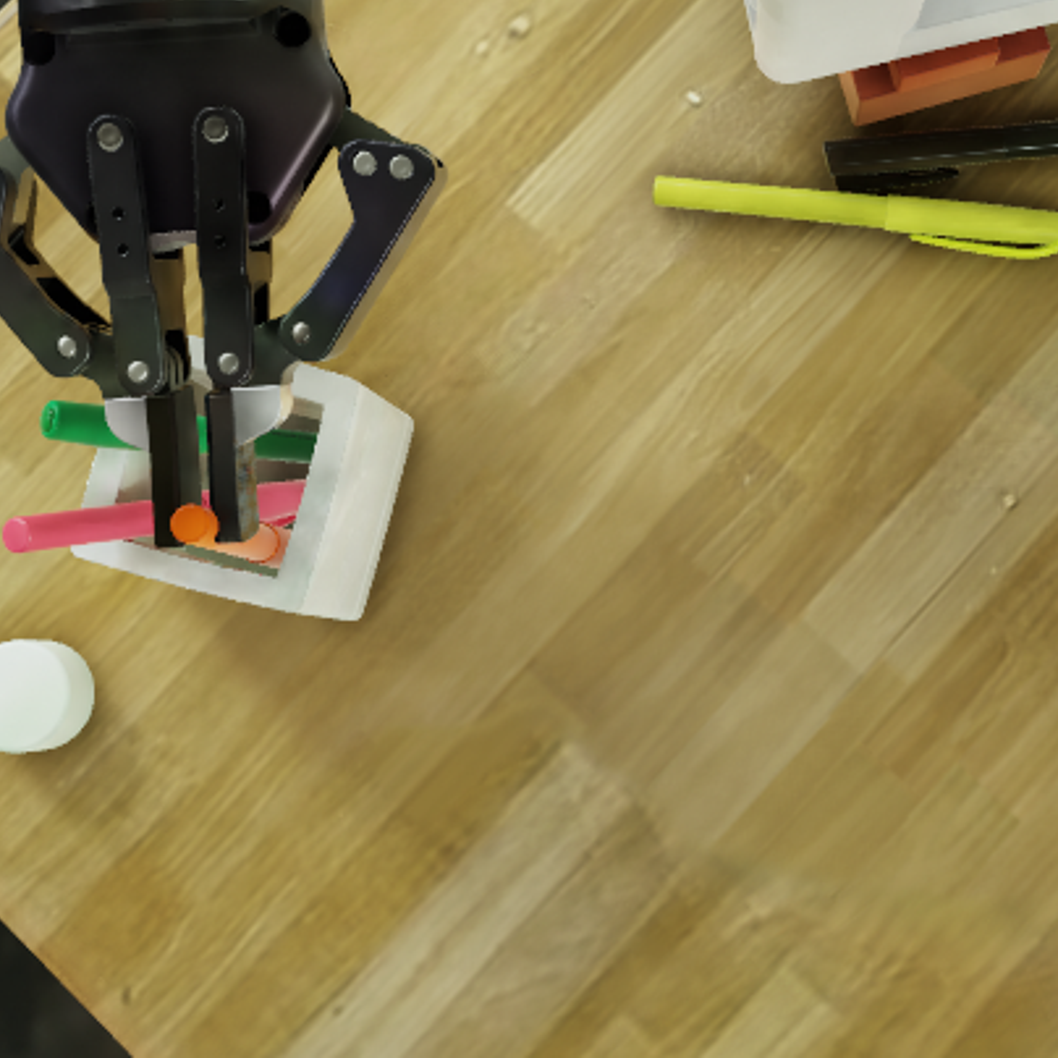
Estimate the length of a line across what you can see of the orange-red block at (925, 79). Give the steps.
True size ~ 6.6 cm
Opposite edges: (846, 100), (1049, 49)
Apparent size = sqrt((1049 - 846)**2 + (100 - 49)**2) = 209 px
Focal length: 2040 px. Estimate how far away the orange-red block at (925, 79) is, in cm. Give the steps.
Distance = focal length * true size / apparent size = 2040 * 6.6 / 209 = 64.4 cm
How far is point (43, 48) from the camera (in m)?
0.521
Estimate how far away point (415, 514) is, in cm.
66.1
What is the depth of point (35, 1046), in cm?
137.2
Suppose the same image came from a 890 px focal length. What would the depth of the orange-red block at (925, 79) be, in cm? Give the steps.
Distance = focal length * true size / apparent size = 890 * 6.6 / 209 = 28.1 cm
